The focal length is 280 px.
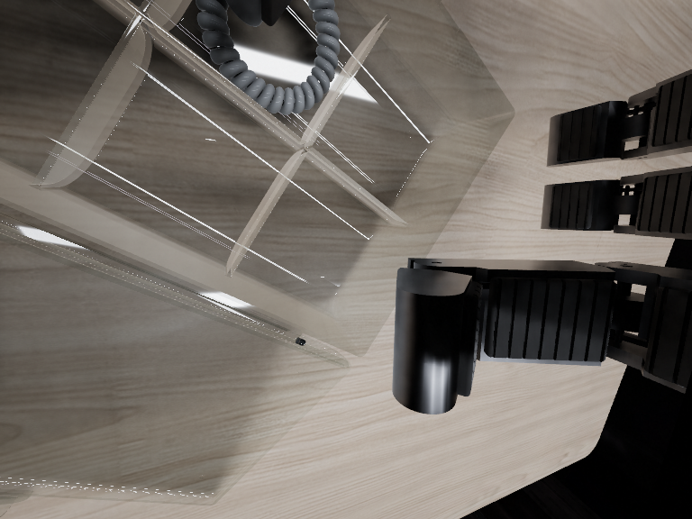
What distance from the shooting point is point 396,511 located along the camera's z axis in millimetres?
231

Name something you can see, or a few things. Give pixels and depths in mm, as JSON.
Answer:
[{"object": "coiled hair tie", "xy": [214, 13], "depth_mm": 91}]

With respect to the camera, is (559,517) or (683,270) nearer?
(683,270)

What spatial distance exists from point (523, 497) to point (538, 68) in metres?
1.61

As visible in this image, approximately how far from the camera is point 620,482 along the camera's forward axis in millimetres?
1036

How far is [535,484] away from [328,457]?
125.4cm

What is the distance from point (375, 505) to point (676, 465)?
276mm

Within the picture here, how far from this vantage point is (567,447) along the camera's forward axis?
33.6 centimetres

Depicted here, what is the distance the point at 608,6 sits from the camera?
185mm

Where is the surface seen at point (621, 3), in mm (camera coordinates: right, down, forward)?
(187, -174, 189)

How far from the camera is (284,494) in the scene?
17.8 centimetres

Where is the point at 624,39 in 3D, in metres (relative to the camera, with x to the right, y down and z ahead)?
(0.200, -0.158, 0.199)

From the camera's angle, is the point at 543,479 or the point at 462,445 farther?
the point at 543,479

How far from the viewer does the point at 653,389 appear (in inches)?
38.30

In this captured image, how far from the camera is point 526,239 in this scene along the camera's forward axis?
0.21 metres

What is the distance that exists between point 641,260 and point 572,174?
0.17 metres

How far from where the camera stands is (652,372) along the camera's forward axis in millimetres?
64

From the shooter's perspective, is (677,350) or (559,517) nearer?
(677,350)
